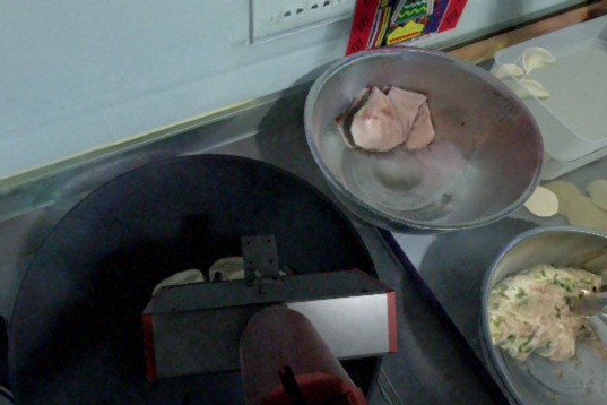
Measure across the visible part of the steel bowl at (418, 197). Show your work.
Physical size ≈ 30.2 cm
Opposite edges: (307, 140), (543, 140)
Size in pixels = 543 - 307 = 236 px
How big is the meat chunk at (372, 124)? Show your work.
Physical size ≈ 7.8 cm
Opposite edges: (363, 105), (386, 151)
Size in pixels = √((386 - 363)² + (151 - 105)²) = 51 px
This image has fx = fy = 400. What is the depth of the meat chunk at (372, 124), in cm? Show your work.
Distance from the camera = focal length × physical size / size in pixels = 400 × 7.8 / 51 = 61.2 cm
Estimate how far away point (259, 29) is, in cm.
52.5
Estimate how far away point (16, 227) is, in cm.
58.2
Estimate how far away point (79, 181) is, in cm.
60.0
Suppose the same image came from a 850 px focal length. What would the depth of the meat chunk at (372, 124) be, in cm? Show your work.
Distance from the camera = focal length × physical size / size in pixels = 850 × 7.8 / 51 = 130.0 cm
